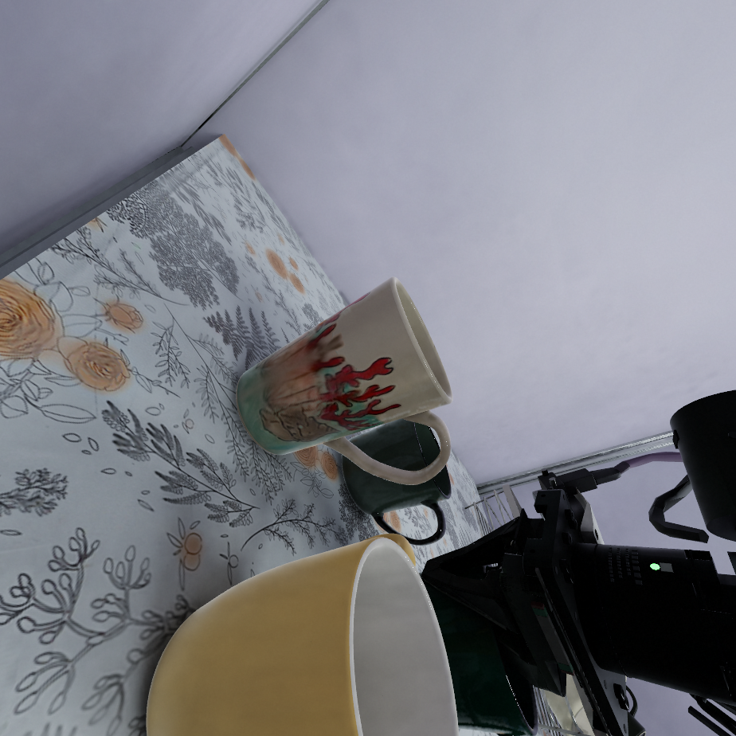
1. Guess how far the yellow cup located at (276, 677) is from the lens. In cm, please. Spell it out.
nine centimetres
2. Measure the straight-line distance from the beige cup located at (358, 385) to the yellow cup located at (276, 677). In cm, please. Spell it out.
fourteen centimetres
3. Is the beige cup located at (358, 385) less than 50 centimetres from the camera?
yes
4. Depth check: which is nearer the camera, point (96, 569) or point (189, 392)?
point (96, 569)
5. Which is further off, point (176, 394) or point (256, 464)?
point (256, 464)
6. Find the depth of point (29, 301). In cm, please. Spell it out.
fourteen centimetres
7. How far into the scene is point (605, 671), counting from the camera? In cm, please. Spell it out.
seventeen centimetres
